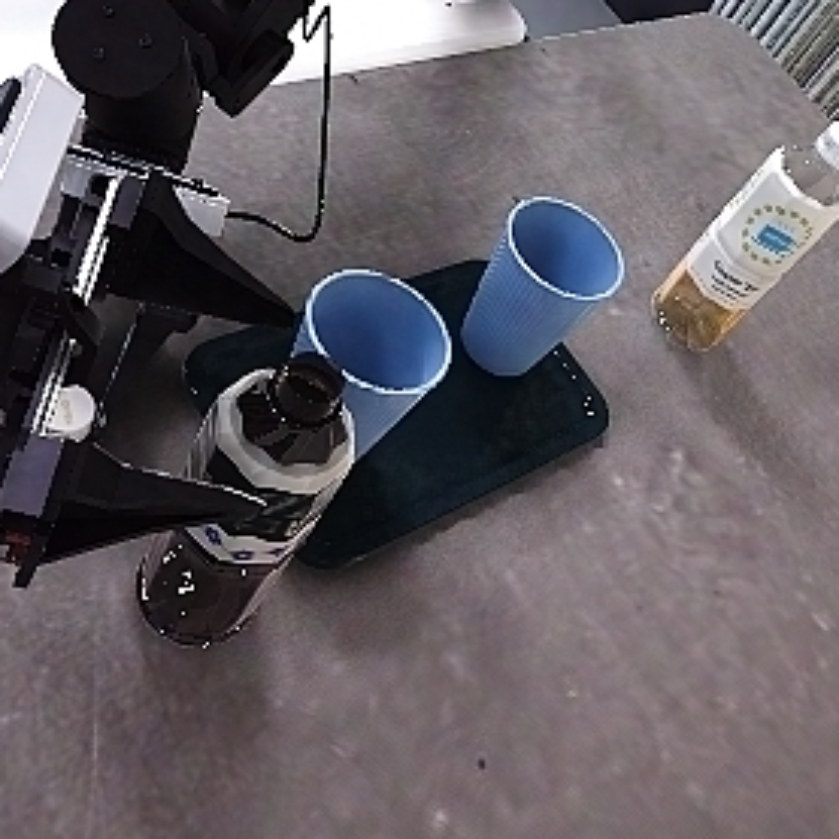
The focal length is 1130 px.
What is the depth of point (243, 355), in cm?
68.3
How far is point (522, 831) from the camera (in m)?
0.60
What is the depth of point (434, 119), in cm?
90.3
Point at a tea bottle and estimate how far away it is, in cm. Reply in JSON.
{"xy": [779, 228], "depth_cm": 77.8}
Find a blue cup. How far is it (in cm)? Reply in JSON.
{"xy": [534, 265], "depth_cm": 76.7}
